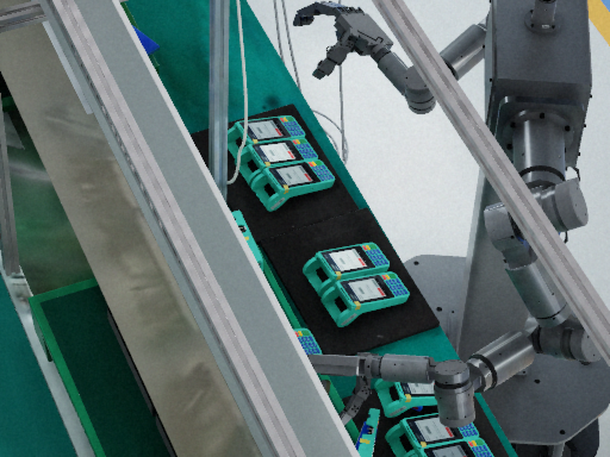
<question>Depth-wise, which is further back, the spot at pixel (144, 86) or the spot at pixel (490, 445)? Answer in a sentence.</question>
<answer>The spot at pixel (490, 445) is the farther one.</answer>
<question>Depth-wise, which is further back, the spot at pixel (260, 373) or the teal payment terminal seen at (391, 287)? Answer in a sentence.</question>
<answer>The teal payment terminal seen at (391, 287) is the farther one.</answer>
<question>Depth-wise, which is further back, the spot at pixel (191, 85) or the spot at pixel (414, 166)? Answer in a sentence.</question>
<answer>The spot at pixel (414, 166) is the farther one.</answer>
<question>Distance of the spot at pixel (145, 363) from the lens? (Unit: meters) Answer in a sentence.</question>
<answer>The spot at pixel (145, 363) sits about 3.80 m away.</answer>
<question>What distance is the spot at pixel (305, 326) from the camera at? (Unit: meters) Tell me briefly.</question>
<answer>4.13 m or so.</answer>
